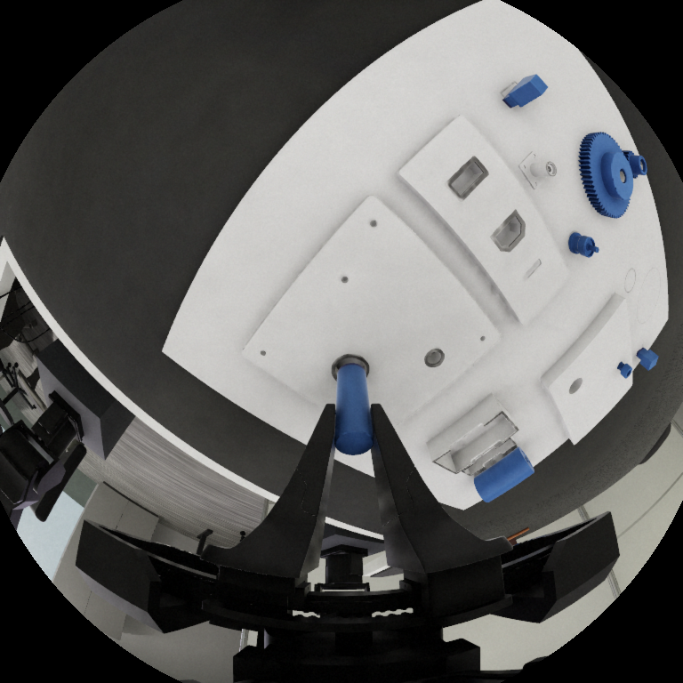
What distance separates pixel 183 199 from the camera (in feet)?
0.37

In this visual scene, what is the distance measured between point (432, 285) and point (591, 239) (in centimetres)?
11.7

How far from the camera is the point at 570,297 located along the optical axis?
13.2 cm

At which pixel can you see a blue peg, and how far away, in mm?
[355, 402], 110 mm

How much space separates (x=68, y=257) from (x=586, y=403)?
0.48m

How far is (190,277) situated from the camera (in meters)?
0.14

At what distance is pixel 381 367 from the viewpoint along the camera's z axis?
0.480 ft

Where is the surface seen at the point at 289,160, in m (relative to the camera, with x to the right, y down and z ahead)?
(-0.025, -0.086, 0.102)

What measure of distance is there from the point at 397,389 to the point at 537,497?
421 mm

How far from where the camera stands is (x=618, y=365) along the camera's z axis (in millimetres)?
145

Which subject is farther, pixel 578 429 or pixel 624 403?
pixel 624 403

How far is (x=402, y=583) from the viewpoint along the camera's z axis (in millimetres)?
61

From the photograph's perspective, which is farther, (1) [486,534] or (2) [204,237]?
(1) [486,534]

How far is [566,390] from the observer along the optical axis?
15.5 cm

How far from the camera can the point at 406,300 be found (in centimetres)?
12.7

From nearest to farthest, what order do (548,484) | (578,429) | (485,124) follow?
(485,124), (578,429), (548,484)

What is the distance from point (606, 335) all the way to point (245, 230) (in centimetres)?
26.8

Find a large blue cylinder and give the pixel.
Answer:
[520, 463]

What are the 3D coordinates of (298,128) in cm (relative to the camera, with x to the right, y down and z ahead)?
(-2.2, -10.7, 9.8)
